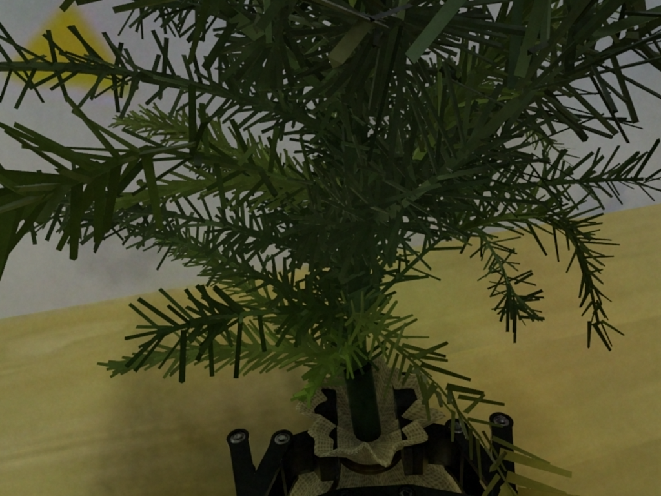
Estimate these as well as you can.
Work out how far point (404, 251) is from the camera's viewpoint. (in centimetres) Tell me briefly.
Point (404, 251) has a depth from the camera of 14 centimetres.
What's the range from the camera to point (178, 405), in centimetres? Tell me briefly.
Point (178, 405) appears at a camera distance of 27 centimetres.
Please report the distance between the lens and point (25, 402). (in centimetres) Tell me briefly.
Measured from the camera, point (25, 402) is 28 centimetres away.
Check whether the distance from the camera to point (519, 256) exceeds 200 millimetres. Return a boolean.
True
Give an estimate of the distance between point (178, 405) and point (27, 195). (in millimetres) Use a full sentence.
The segment joining point (178, 405) and point (27, 195) has a length of 242 millimetres.
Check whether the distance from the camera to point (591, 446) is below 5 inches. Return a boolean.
False
